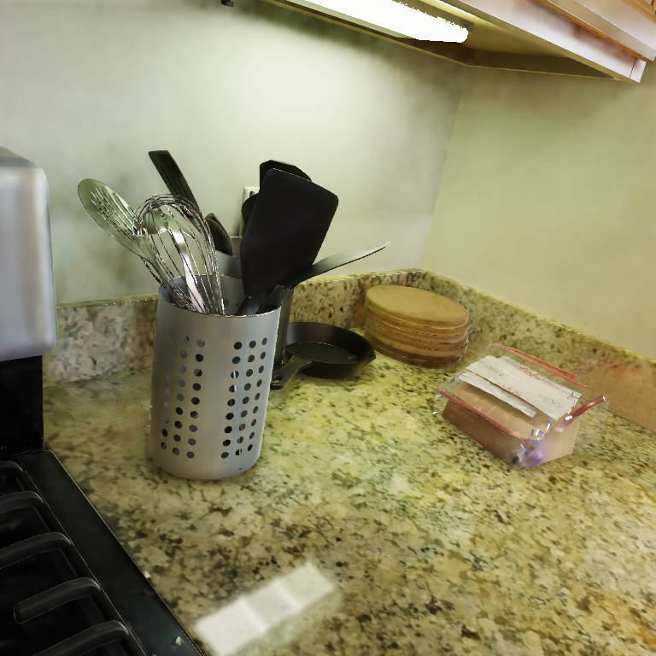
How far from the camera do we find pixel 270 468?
621 mm

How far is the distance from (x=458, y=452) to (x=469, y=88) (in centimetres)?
67.5

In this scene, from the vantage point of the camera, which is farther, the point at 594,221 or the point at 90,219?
the point at 594,221

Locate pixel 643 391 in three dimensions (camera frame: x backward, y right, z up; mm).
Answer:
(-872, 473, -95)

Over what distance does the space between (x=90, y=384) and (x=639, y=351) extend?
790 mm

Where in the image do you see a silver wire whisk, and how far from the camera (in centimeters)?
[220,306], 58.2 centimeters

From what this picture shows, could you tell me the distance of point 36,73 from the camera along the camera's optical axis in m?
0.589

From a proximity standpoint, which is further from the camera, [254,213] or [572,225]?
[572,225]

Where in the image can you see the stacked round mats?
(430, 302)

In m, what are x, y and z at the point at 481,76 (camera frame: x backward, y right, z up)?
(-1.025, 0.270, 0.443)

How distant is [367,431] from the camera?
72.8 cm

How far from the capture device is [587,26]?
2.180 feet

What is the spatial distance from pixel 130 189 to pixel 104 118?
0.278ft

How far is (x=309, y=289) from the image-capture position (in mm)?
944

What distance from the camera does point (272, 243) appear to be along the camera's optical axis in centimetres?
58.2

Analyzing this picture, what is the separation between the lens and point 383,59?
2.946ft

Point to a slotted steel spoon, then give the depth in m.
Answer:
(87, 185), 0.529 m

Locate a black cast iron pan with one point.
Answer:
(334,342)

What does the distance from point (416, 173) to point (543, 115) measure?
0.229 meters

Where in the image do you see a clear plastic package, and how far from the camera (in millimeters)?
(500, 402), 727 millimeters

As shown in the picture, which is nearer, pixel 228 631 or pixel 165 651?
pixel 165 651

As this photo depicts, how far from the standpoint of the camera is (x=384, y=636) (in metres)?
0.445

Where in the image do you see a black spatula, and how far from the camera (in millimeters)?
(272, 260), 586 millimeters
